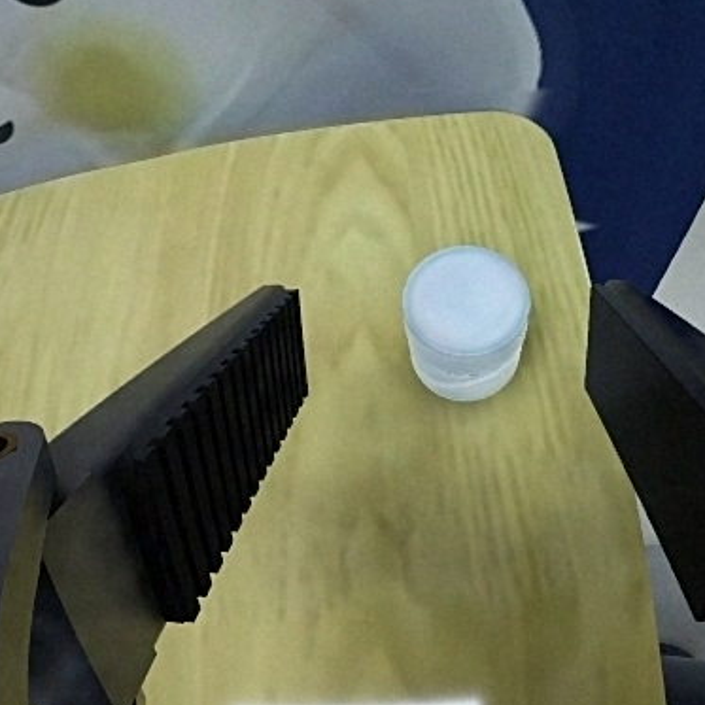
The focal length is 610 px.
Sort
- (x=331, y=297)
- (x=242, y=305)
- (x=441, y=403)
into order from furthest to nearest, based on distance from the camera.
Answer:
1. (x=331, y=297)
2. (x=441, y=403)
3. (x=242, y=305)

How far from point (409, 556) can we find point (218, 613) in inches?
2.26

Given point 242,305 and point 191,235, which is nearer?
point 242,305

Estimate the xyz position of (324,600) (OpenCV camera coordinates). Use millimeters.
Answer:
(-9, 68, 159)

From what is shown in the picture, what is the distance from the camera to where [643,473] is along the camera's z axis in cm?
7.1

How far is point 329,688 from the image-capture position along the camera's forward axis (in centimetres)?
14.9

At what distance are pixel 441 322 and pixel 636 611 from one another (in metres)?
0.095

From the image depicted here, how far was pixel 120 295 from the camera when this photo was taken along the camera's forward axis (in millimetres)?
214

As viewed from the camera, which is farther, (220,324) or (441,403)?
(441,403)

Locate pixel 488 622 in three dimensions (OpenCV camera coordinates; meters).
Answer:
(0.035, 0.072, 0.150)

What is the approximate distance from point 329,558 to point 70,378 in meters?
0.112

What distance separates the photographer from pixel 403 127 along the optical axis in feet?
0.747

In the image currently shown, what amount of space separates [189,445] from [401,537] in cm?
11.3

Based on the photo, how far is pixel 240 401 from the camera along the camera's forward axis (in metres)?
0.079

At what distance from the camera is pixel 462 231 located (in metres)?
0.203

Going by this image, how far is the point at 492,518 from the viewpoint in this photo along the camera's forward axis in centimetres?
16.1

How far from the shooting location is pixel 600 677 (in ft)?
0.451
